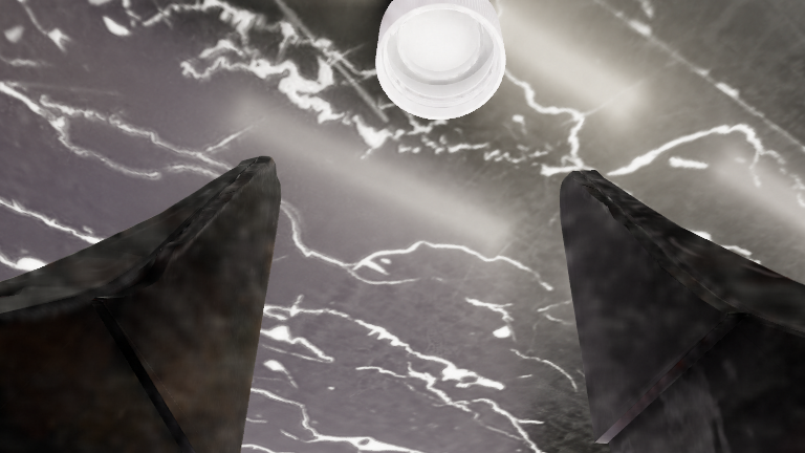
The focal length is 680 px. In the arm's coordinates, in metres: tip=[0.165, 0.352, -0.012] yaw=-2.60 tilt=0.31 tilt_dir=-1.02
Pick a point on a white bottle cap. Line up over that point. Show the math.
White bottle cap: at (431, 54)
Spot straight below the gripper: (420, 43)
Gap right in the image ≈ 0.003 m
Gap up in the image ≈ -0.003 m
Image right, in the arm's axes = (cos(yaw), sin(yaw)) = (cos(-2.60), sin(-2.60)) = (-0.857, -0.516)
Image up, in the arm's axes = (-sin(yaw), cos(yaw)) = (0.516, -0.857)
Move = gap right * image right + gap up * image up = 0.003 * (-0.857, -0.516) + (-0.003) * (0.516, -0.857) = (-0.004, 0.001) m
Target = tip + move = (0.165, 0.352) + (-0.004, 0.001) = (0.161, 0.353) m
Length of the move = sqrt((-0.004)^2 + 0.001^2) = 0.004 m
Lined up to begin with (within 0.02 m)? 0.004 < 0.02, so yes
